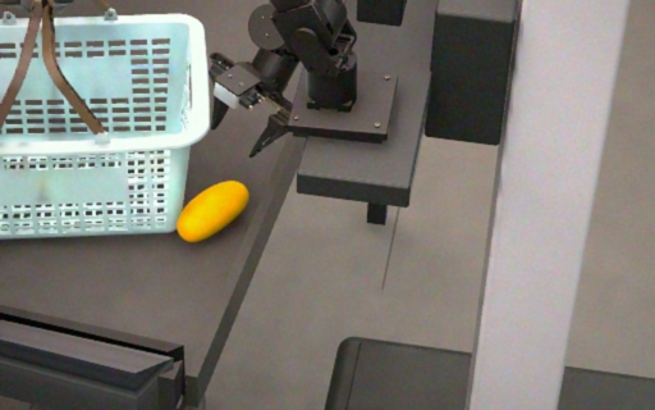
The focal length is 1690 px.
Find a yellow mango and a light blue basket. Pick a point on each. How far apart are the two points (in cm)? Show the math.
Yellow mango: pixel (207, 209), depth ≈ 228.8 cm
Light blue basket: pixel (86, 82), depth ≈ 241.2 cm
Difference across the image ≈ 25.7 cm
Depth difference = 241.2 - 228.8 = 12.4 cm
Distance = √(difference across the image² + depth difference²) = √(25.7² + 12.4²) = 28.5 cm
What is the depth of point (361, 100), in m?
2.05
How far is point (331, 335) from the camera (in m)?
3.32
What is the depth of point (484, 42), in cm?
209.1
